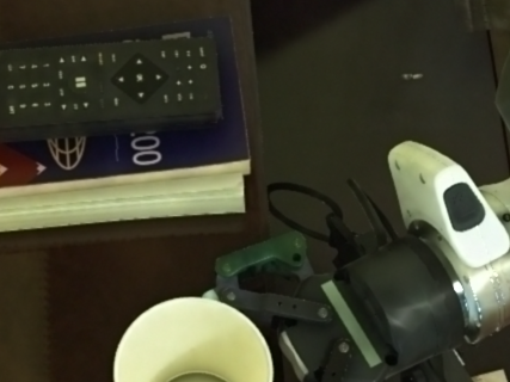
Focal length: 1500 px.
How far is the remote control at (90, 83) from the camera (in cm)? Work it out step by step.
Real size ≈ 5.9 cm
Edges: (88, 44), (94, 136)
Size in pixels = √((94 - 88)² + (136 - 44)²) = 92 px
Distance = focal length · real size / size in pixels = 1500 · 5.9 / 92 = 96.2 cm
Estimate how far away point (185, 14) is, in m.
1.057
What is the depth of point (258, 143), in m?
1.027
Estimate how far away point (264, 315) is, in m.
0.928
